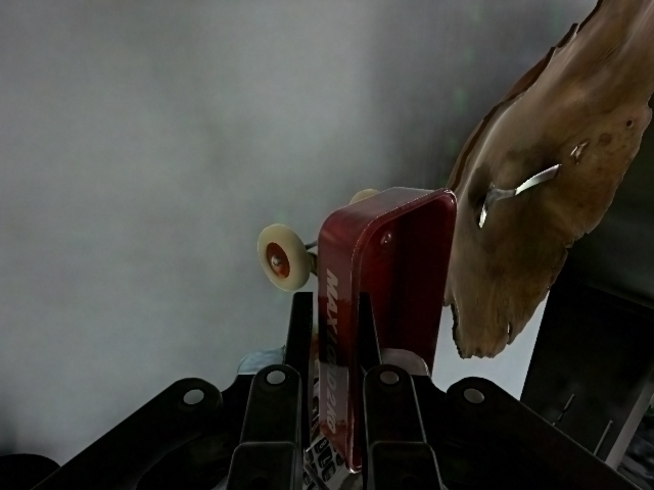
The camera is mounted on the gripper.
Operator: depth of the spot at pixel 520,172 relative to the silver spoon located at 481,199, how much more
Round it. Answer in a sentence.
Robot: Seen from the camera, the spot at pixel 520,172 lies further off than the silver spoon located at 481,199 by about 7 centimeters.
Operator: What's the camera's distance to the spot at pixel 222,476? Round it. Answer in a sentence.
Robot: The range from the camera to the spot at pixel 222,476 is 10 centimeters.
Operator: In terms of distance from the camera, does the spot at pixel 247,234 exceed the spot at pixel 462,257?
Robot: no
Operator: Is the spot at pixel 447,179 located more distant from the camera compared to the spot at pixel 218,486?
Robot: yes
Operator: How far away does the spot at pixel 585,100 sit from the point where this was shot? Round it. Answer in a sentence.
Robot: Along the camera's viewing axis, the spot at pixel 585,100 is 34 centimeters out.
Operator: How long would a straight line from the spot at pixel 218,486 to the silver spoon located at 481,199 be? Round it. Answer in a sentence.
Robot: The 3D distance between the spot at pixel 218,486 and the silver spoon located at 481,199 comes to 24 centimeters.
